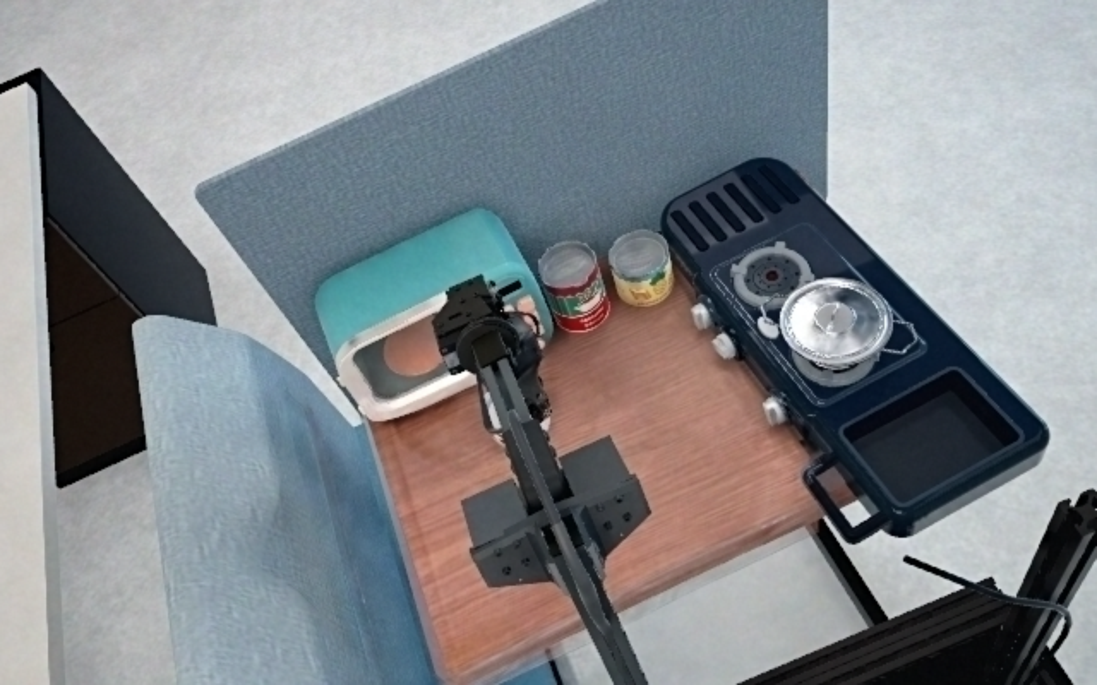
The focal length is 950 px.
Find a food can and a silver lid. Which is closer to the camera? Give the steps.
Food can: at (576, 271), depth ≈ 102.4 cm
Silver lid: at (833, 317), depth ≈ 88.1 cm
Comparison: 88.1 < 102.4
Answer: silver lid
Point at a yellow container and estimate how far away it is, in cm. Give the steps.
Pixel: (643, 257)
Edges: (633, 231), (648, 306)
Span in pixels = √((648 − 633)² + (306 − 231)²) = 76 px
Actual span ≈ 8.6 cm
Depth = focal length × actual span / span in pixels = 950 × 8.6 / 76 = 107.5 cm
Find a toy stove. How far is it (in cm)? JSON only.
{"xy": [899, 410], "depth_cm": 90.2}
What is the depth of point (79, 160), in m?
1.84
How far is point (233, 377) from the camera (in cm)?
105.5
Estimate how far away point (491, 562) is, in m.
0.56
